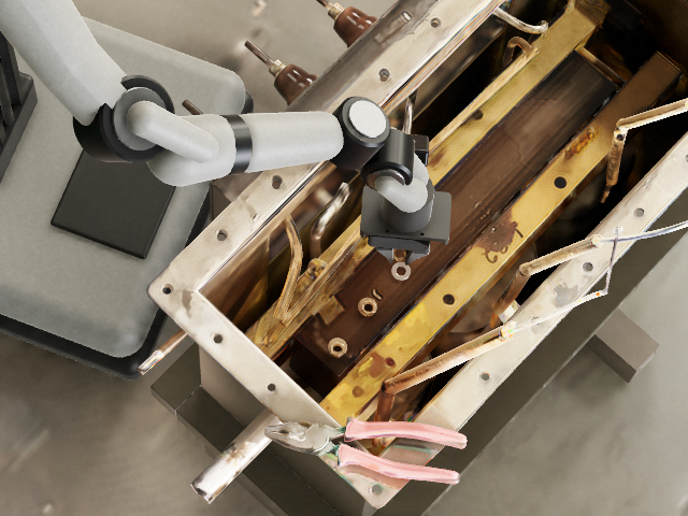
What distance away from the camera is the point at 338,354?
8.557 ft

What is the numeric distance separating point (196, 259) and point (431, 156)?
0.373m

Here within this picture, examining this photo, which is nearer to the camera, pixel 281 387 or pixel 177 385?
pixel 281 387

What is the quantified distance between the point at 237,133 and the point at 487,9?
49.1cm

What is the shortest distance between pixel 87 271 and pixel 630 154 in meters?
0.820

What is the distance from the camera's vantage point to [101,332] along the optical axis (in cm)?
316.0

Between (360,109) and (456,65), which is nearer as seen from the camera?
(360,109)

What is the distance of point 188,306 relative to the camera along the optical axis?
8.133 feet

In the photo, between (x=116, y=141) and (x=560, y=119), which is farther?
(x=560, y=119)

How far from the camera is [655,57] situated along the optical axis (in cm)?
277.0

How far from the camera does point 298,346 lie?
2.643m

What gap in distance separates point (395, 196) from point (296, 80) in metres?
0.309

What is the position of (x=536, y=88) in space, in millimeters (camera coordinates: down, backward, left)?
(-211, -2738, -241)

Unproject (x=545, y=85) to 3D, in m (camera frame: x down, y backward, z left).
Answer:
(-0.215, -2.740, -0.252)

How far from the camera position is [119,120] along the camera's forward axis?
218.4 cm

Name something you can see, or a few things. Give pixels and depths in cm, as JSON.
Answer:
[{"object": "pink handled pliers", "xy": [321, 433], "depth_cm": 244.0}]

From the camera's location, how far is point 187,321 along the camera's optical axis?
2474 mm

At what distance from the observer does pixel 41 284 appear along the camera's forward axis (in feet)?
10.399
